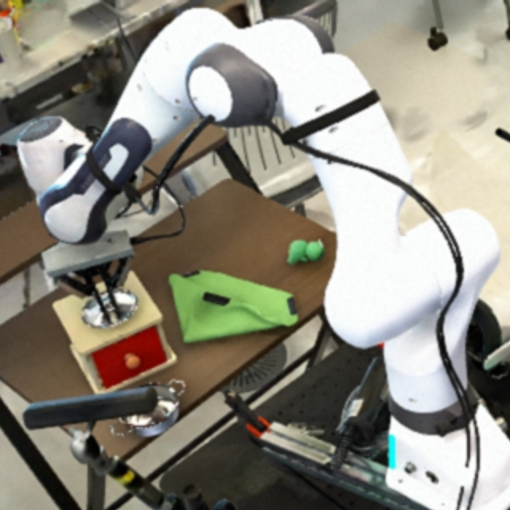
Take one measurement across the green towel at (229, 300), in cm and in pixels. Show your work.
True size ≈ 19.5 cm
Edges: (177, 309), (284, 291)
Size in pixels = sqrt((284 - 177)^2 + (309 - 291)^2) = 109 px
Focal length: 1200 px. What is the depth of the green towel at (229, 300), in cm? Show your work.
Depth = focal length * true size / size in pixels = 1200 * 19.5 / 109 = 214.7 cm
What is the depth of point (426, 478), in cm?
169.7
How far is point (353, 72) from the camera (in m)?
1.462
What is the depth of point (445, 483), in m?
1.669
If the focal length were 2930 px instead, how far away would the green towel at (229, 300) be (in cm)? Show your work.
Depth = focal length * true size / size in pixels = 2930 * 19.5 / 109 = 524.2 cm
